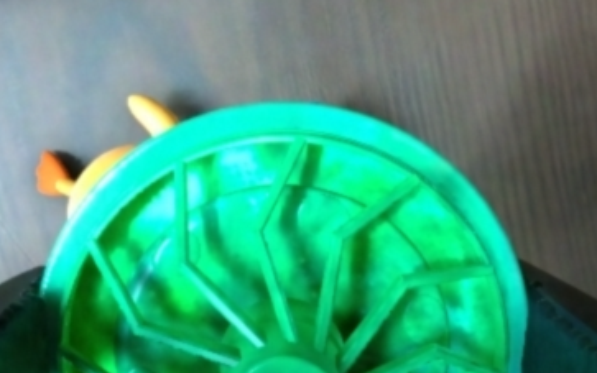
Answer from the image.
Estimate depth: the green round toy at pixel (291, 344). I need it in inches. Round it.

The green round toy at pixel (291, 344) sits about 2 inches away.

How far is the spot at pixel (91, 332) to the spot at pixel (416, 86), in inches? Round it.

~8 inches

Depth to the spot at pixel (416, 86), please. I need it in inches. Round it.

It's about 10 inches away.

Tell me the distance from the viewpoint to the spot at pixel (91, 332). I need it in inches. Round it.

Somewhere near 3 inches.

